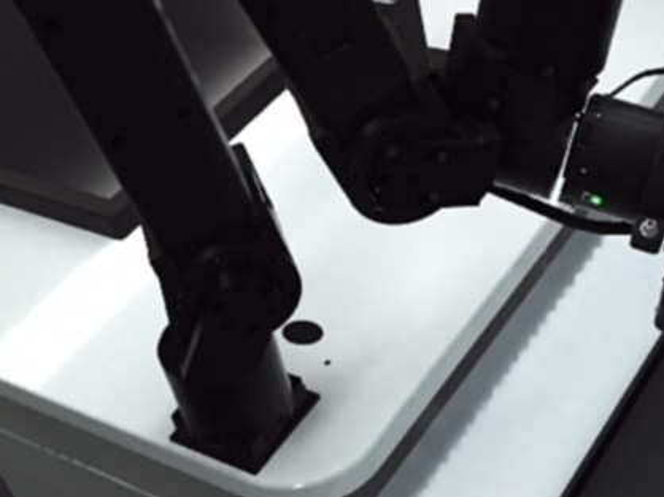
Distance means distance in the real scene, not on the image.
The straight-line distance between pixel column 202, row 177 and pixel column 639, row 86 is 413 mm.
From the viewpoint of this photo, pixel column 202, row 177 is 553 mm away.
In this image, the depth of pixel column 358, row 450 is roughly 650 mm.
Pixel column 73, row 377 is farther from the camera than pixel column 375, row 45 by 212 mm.
